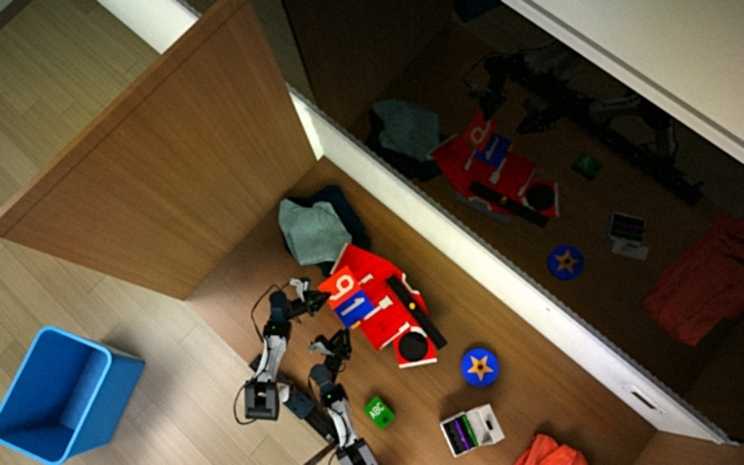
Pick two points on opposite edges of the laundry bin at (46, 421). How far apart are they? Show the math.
Physical size ≈ 53.0 cm
Edge pixels: (16, 376), (118, 423)
Size in the image = sqrt((118 - 16)^2 + (423 - 376)^2) = 112 px
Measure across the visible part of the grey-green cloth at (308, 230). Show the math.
Physical size ≈ 22.1 cm
Edge pixels: (286, 241), (338, 217)
Size in the image = sqrt((338 - 286)^2 + (241 - 217)^2) = 57 px
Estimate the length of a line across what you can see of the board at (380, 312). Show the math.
Physical size ≈ 23.3 cm
Edge pixels: (363, 332), (407, 284)
Size in the image = sqrt((407 - 363)^2 + (332 - 284)^2) = 65 px
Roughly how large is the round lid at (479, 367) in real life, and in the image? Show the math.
Physical size ≈ 13.0 cm
Edge pixels: (466, 354), (492, 380)
Size in the image = sqrt((492 - 466)^2 + (380 - 354)^2) = 37 px
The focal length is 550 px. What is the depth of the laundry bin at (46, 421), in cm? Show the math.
Depth = focal length * physical size / size in the image = 550 * 53.0 / 112 = 260.3 cm
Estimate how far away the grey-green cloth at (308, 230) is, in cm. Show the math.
Depth = focal length * physical size / size in the image = 550 * 22.1 / 57 = 213.2 cm
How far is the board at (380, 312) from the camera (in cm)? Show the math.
Depth = focal length * physical size / size in the image = 550 * 23.3 / 65 = 197.2 cm
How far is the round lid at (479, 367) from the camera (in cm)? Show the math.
Depth = focal length * physical size / size in the image = 550 * 13.0 / 37 = 193.2 cm
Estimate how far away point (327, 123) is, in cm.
187.3
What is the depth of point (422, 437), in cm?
197.9
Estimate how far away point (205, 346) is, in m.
2.865
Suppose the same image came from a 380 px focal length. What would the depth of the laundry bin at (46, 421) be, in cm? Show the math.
Depth = focal length * physical size / size in the image = 380 * 53.0 / 112 = 179.8 cm
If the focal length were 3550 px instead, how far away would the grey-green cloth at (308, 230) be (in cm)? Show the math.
Depth = focal length * physical size / size in the image = 3550 * 22.1 / 57 = 1376.4 cm
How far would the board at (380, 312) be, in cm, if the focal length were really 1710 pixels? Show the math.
Depth = focal length * physical size / size in the image = 1710 * 23.3 / 65 = 613.0 cm
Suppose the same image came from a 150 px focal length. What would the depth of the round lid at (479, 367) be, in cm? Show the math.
Depth = focal length * physical size / size in the image = 150 * 13.0 / 37 = 52.7 cm
